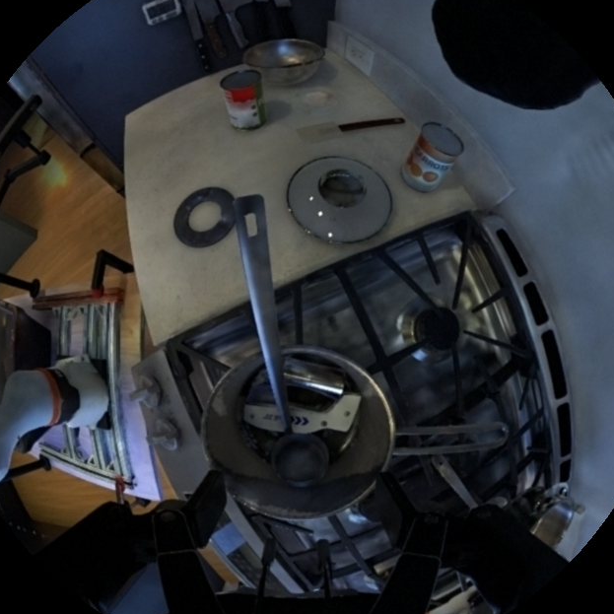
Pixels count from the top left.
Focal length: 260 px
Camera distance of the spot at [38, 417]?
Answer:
approx. 9.4 inches
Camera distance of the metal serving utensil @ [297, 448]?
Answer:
approx. 11.0 inches
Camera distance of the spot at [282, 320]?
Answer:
approx. 15.1 inches
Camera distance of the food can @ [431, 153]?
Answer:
approx. 12.0 inches
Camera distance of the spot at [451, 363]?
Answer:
approx. 14.9 inches
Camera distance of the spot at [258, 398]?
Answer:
approx. 11.6 inches
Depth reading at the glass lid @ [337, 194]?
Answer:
approx. 14.0 inches
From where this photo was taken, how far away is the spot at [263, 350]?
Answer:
approx. 7.7 inches
